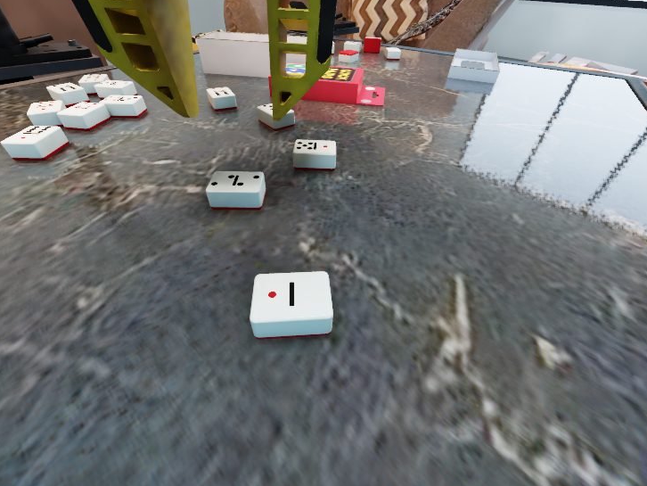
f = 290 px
<question>Do you think pixel (44, 446) or the white storage box at (225, 51) is closer to the camera?</question>
<answer>pixel (44, 446)</answer>
<question>Do you think pixel (378, 131) or the white domino tile at (280, 298) is closer to the camera?</question>
<answer>the white domino tile at (280, 298)</answer>
<question>Do you think pixel (231, 130) or pixel (362, 2) is closer to the camera?</question>
<answer>pixel (231, 130)</answer>
